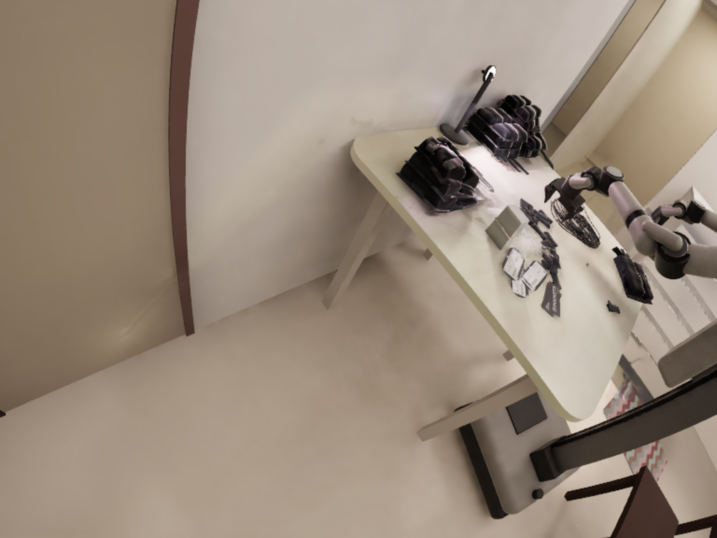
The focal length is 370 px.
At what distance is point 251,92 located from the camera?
0.629 m

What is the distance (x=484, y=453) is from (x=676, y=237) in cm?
98.8

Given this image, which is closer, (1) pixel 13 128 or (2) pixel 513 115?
(1) pixel 13 128

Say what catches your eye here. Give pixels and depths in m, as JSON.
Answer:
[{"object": "black bag", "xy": [637, 279], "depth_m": 1.015}, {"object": "dark stand", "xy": [452, 130], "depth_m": 1.134}, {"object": "pouch", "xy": [433, 150], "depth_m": 0.800}]

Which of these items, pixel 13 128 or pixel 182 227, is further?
pixel 182 227

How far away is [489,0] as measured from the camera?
0.742m

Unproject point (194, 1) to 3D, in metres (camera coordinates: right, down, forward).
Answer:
(-0.239, -0.390, 0.400)

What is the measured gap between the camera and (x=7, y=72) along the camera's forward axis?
28.4cm

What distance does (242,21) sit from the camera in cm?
48.8

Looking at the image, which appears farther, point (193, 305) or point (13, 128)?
point (193, 305)

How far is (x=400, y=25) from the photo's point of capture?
68.7cm

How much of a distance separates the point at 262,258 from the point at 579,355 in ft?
3.146

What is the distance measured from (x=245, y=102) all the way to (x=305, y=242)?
65.8 centimetres

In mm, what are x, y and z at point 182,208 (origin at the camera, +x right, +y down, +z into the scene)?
(-389, -133, 743)

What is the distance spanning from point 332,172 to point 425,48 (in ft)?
1.402

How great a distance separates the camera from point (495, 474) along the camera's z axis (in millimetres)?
1121

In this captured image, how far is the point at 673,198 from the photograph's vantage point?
176.6 cm

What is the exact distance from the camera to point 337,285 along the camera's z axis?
137.0 centimetres
